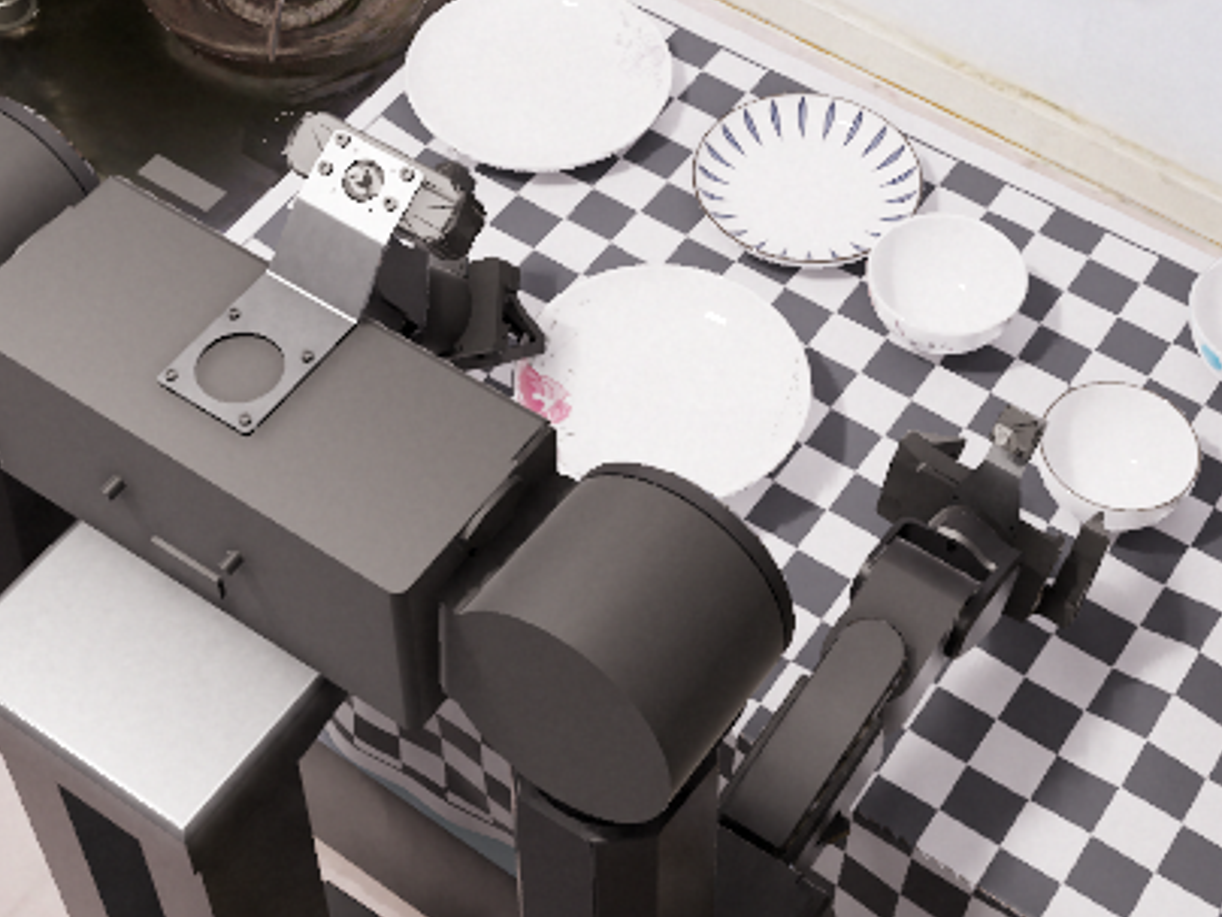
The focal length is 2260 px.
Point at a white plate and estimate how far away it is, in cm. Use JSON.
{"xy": [488, 55], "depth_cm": 186.2}
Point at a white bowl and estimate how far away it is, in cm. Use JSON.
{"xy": [1087, 461], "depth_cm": 160.3}
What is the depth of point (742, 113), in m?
1.797
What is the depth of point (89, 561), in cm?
107.5
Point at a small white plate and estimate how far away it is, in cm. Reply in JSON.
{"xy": [751, 186], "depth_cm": 177.2}
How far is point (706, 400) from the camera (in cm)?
160.3
